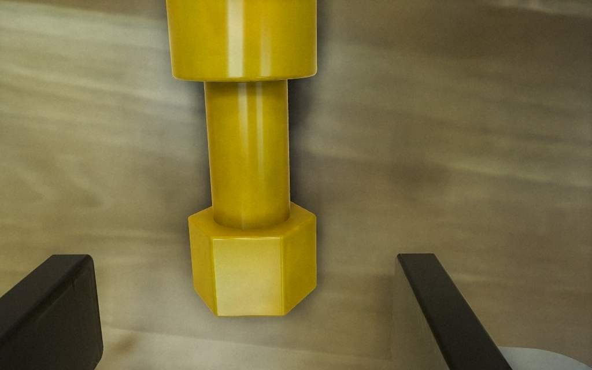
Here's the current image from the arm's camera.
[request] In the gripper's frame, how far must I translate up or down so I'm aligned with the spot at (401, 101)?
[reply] Up: 36mm
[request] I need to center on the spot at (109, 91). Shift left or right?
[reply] Left
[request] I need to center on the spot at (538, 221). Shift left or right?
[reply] Right
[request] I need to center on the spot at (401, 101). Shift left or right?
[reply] Right
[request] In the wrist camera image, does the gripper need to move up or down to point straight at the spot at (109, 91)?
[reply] Up
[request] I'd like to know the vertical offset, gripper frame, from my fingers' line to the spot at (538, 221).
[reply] Up: 6mm
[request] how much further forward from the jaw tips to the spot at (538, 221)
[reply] 30mm
